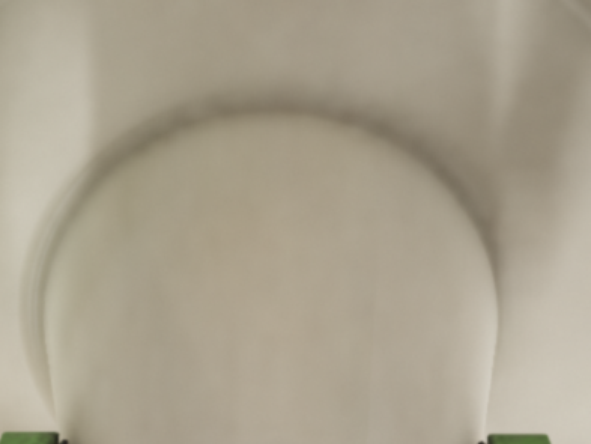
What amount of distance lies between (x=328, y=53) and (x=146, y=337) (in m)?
0.055

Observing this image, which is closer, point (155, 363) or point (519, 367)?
point (155, 363)

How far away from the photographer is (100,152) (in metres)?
0.170

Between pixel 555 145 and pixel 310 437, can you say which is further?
pixel 555 145

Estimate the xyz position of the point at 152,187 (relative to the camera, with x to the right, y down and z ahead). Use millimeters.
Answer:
(-20, -5, 158)

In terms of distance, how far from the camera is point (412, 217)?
0.157 m

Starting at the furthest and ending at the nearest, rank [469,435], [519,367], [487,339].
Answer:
[519,367] → [487,339] → [469,435]

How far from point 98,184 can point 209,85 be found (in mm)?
23

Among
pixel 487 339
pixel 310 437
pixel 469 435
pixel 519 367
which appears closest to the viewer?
pixel 310 437

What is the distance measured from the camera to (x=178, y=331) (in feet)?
0.429

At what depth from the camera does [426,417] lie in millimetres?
127

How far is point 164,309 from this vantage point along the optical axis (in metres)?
0.135

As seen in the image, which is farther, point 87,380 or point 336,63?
point 336,63

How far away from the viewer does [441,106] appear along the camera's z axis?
0.554 feet

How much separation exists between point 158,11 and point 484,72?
0.049 m

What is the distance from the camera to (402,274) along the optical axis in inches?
5.69

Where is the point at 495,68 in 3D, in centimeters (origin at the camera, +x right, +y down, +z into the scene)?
(3.0, -2.3, 16.7)

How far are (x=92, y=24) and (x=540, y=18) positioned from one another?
6.5 centimetres

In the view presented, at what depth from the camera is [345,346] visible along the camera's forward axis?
0.128 meters

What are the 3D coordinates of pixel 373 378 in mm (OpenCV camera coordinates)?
(9, 18, 126)

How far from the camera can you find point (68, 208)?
17.3 cm
